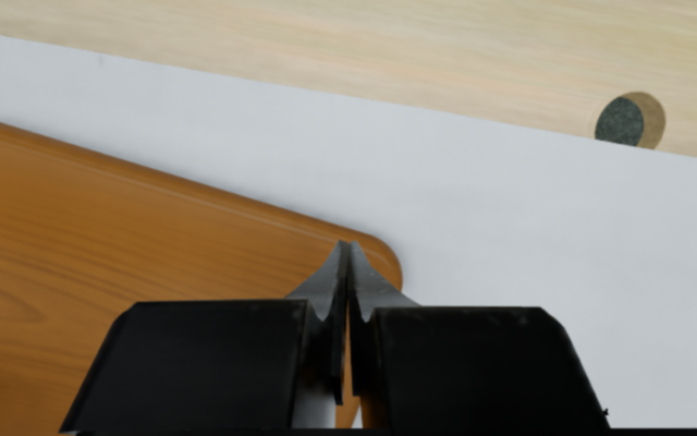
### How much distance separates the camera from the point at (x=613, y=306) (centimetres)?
I'd say 21.4 cm.

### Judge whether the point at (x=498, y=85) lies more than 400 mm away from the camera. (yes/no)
No.

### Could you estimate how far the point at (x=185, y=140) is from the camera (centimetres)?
19.3 cm or so.

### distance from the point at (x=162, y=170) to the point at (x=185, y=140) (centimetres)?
It comes to 2.6 cm.

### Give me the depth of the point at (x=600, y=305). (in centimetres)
21.4 cm from the camera.

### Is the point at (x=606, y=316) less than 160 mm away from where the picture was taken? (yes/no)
No.

